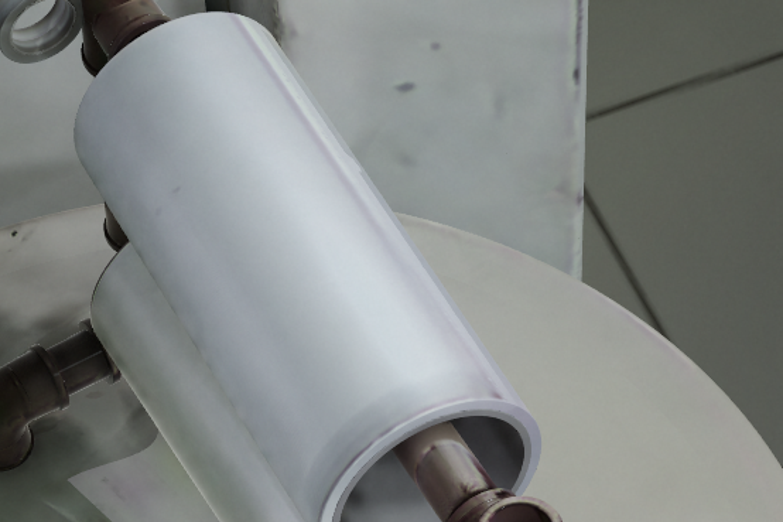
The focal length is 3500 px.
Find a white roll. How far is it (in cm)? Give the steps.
Location: (248, 159)
Edges: (202, 357), (401, 225)
Size in pixels = √((401 − 202)² + (357 − 225)²) = 239 px
Actual size ≈ 9.7 cm
Depth = focal length × actual size ÷ size in pixels = 3500 × 9.7 ÷ 239 = 142.1 cm
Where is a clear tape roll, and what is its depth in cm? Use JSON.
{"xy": [34, 50], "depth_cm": 150.2}
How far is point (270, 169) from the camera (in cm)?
141.9
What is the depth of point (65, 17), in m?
1.503
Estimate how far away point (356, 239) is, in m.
1.397
